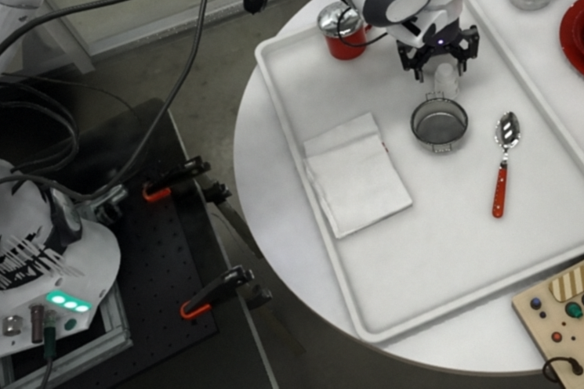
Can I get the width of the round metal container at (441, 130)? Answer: My estimate is 9.9 cm.
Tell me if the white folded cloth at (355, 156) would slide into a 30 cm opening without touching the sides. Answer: yes
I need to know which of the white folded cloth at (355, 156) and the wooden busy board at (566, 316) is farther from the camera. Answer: Farther: the white folded cloth
